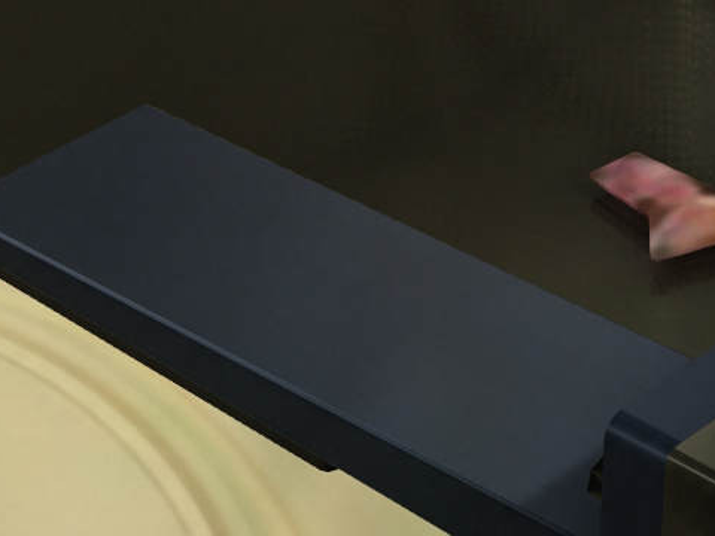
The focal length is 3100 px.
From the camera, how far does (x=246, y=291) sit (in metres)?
0.28

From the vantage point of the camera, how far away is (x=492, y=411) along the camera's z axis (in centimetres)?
26.7

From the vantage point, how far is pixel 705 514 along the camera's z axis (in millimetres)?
230

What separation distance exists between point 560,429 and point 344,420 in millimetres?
19

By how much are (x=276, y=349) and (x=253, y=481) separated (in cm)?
21.2

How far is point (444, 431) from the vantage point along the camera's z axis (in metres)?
0.27

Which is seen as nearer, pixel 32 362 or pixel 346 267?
pixel 346 267

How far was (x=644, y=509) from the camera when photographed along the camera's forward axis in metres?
0.23

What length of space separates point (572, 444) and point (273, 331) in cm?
3.2

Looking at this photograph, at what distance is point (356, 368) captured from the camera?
0.27 metres

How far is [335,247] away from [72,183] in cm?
2.9

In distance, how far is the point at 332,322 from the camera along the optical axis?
0.920ft

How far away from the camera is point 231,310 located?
0.28 meters

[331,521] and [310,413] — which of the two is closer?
[310,413]

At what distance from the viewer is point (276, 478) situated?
492mm

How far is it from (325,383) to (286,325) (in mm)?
10

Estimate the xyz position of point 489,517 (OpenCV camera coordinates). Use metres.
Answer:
(0.011, 0.021, 0.259)

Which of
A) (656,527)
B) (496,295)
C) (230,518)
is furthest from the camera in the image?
(230,518)

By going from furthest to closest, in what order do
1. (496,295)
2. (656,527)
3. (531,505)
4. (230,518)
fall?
(230,518) > (496,295) > (531,505) > (656,527)

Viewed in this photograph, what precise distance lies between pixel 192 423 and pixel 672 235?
12.3cm

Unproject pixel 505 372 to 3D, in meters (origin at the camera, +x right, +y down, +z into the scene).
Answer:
(0.013, 0.009, 0.272)

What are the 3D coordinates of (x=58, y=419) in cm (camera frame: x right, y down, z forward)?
(-4.8, 2.4, 49.7)

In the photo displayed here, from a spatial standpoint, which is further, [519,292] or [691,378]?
[519,292]
